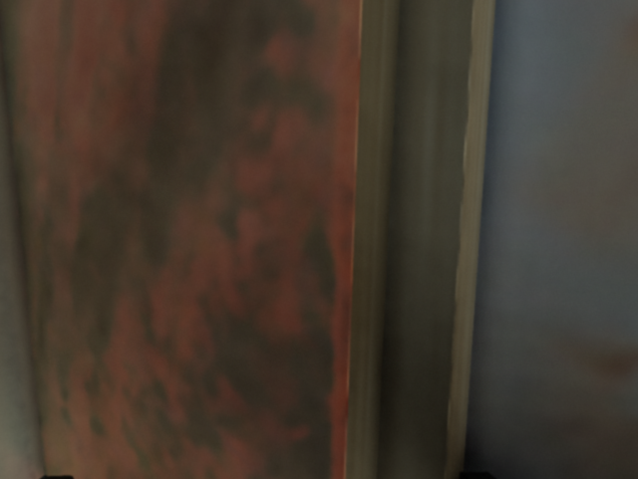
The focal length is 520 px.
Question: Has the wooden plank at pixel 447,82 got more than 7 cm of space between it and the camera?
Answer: Yes

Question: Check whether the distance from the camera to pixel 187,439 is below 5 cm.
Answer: No

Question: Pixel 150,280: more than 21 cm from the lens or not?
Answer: No

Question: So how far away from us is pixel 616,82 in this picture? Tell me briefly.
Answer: Depth: 9.9 cm.

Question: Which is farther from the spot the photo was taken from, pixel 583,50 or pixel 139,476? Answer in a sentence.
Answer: Pixel 139,476 sits farther back.

